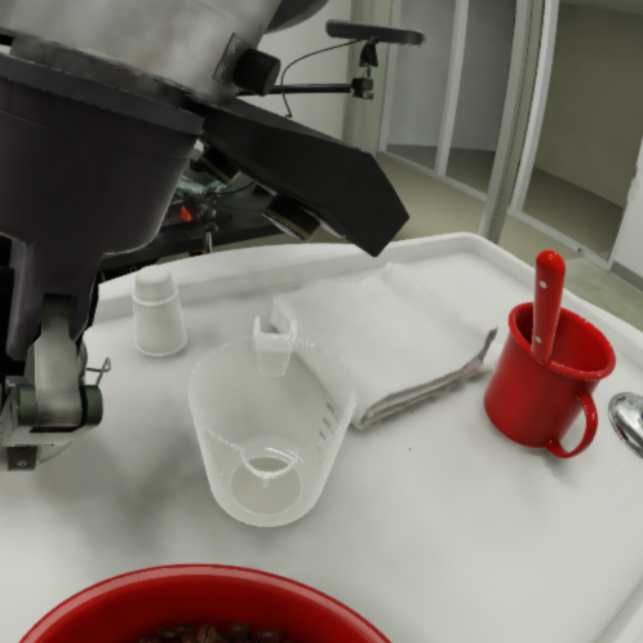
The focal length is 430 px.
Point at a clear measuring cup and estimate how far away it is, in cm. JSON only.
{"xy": [257, 391], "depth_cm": 25.3}
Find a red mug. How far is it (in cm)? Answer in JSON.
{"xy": [579, 349], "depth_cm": 27.6}
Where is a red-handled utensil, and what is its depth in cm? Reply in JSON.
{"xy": [551, 278], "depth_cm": 17.8}
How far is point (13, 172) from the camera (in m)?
0.092
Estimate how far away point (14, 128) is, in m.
0.088
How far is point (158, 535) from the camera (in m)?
0.215
